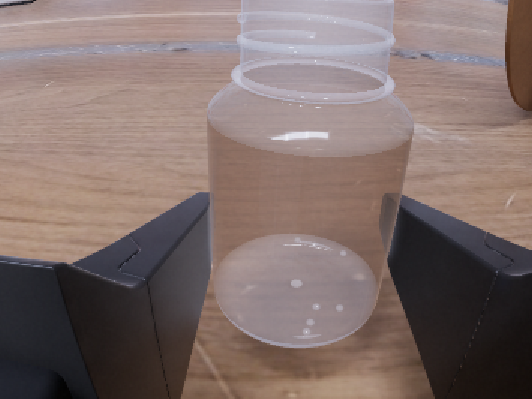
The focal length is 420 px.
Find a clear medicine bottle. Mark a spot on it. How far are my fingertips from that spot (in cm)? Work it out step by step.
Where the fingertips would meet: at (291, 213), depth ≈ 11.1 cm
Clear medicine bottle: at (322, 105), depth ≈ 7.4 cm
Forward = object depth − fingertip depth = 7.4 − 11.1 = -3.7 cm
Right of the fingertips ≈ 0.3 cm
Down from the fingertips ≈ -2.5 cm
Distance = √(forward² + right² + down²) = √((-3.7)² + 0.3² + (-2.5)²) = 4.5 cm
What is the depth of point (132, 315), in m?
0.052
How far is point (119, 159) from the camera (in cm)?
19.5
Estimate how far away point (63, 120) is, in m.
0.225
